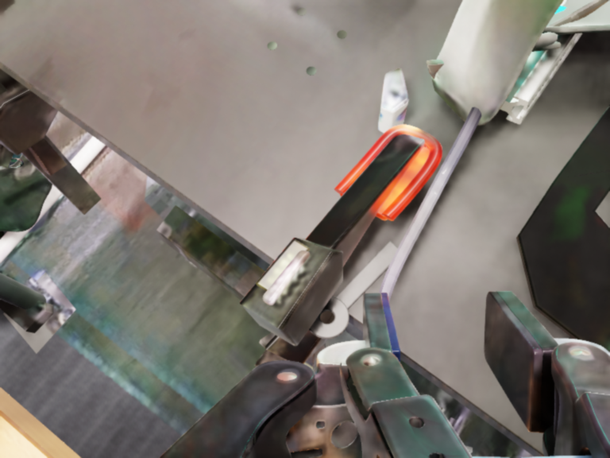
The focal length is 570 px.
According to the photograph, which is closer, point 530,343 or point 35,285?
point 530,343

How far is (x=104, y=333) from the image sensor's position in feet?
3.61

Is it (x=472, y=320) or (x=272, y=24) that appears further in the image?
(x=272, y=24)

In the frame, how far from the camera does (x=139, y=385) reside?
41.85 inches

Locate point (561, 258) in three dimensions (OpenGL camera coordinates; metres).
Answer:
(0.108, -0.013, -0.242)

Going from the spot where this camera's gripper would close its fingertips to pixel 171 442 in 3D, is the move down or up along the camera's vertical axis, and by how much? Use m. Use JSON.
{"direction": "down", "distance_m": 0.353}

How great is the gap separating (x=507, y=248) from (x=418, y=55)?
0.11 m

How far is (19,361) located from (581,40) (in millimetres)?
1107

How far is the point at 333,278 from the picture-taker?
0.21 metres

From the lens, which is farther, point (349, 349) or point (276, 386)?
point (349, 349)

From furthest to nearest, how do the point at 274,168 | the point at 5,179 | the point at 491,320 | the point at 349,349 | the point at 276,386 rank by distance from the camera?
the point at 5,179
the point at 274,168
the point at 491,320
the point at 349,349
the point at 276,386

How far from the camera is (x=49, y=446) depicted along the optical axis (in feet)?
0.73

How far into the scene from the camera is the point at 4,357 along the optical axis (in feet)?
3.58

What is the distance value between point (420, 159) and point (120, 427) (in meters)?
0.97

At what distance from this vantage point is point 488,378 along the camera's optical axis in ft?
0.76

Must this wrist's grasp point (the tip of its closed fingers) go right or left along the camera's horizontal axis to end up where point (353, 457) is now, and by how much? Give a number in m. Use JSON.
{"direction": "left", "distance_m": 0.028}

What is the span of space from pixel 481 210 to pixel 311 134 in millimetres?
86

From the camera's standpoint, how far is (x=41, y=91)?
0.29m

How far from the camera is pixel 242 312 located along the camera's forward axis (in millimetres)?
1102

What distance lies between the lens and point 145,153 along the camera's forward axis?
0.898ft

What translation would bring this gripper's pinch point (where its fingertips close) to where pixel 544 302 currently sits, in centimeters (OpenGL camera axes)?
(5.9, -0.2, -6.5)

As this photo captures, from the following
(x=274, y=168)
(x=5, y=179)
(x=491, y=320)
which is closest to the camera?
(x=491, y=320)

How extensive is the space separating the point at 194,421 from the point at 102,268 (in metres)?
0.35

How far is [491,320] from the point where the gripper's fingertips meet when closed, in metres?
0.02

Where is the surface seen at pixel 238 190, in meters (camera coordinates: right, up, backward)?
(-0.031, 0.018, -0.265)

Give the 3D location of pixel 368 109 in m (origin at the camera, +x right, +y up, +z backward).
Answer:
(0.030, 0.058, -0.277)

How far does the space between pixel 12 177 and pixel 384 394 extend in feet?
3.81
